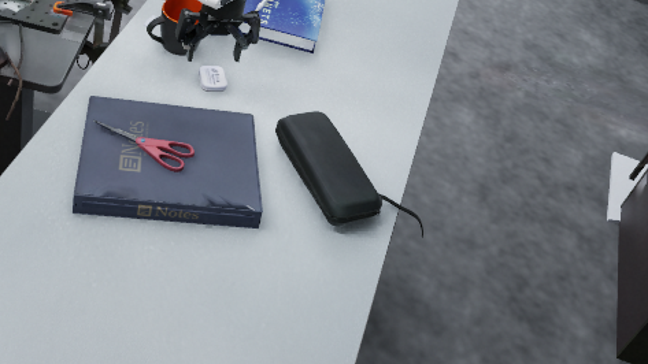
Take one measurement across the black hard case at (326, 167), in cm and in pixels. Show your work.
Real size: about 10.1 cm
Edge pixels: (303, 183), (352, 152)
Apparent size = sqrt((352 - 303)^2 + (183 - 152)^2) = 58 px
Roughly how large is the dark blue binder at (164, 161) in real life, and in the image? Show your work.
Real size: about 29.2 cm
Edge pixels: (79, 154), (258, 169)
Apparent size = sqrt((258 - 79)^2 + (169 - 154)^2) = 180 px
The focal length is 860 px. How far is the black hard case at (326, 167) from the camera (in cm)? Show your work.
Depth = focal length * real size / apparent size = 860 * 10.1 / 58 = 149.8 cm
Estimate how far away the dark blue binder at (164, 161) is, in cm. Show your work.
Depth = focal length * real size / apparent size = 860 * 29.2 / 180 = 139.5 cm
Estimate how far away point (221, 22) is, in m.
1.519
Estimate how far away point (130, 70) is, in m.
1.590
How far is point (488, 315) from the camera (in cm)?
232.0
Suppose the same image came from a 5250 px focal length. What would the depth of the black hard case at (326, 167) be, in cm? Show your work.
Depth = focal length * real size / apparent size = 5250 * 10.1 / 58 = 914.2 cm
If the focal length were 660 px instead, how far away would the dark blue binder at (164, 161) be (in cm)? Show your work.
Depth = focal length * real size / apparent size = 660 * 29.2 / 180 = 107.1 cm
